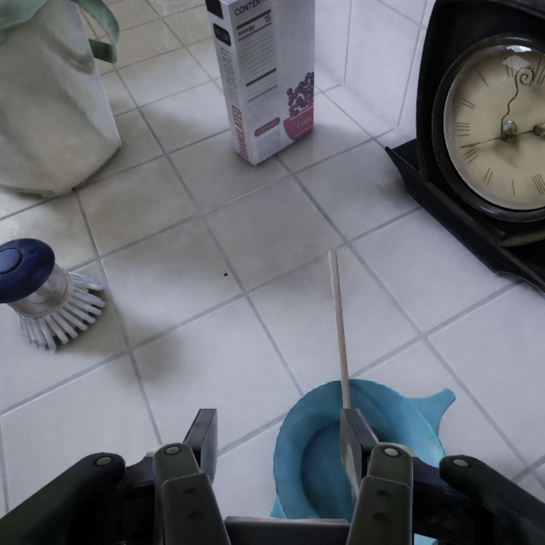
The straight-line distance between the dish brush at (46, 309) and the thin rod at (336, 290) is twenty-four centimetres.
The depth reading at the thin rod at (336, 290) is twenty-three centimetres.
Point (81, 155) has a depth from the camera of forty-two centimetres.
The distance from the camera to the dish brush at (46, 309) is thirty-one centimetres.
